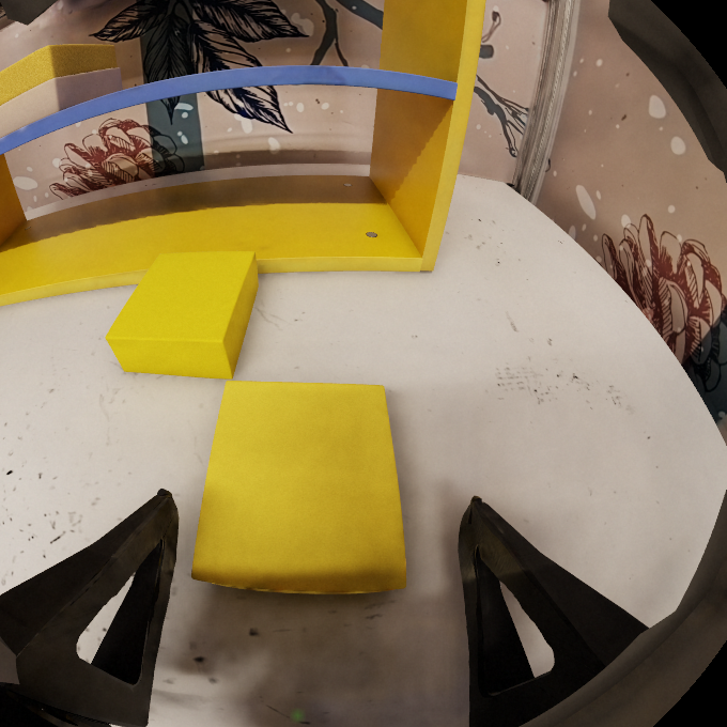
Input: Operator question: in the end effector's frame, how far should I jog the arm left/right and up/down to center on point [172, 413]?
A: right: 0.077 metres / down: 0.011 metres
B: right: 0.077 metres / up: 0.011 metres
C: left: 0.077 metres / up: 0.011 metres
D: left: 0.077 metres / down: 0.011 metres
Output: D
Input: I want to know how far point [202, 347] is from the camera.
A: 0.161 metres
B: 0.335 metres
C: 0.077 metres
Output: A
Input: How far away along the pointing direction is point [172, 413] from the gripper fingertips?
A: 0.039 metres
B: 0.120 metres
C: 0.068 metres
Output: C
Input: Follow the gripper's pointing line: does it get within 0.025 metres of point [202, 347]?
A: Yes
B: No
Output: B
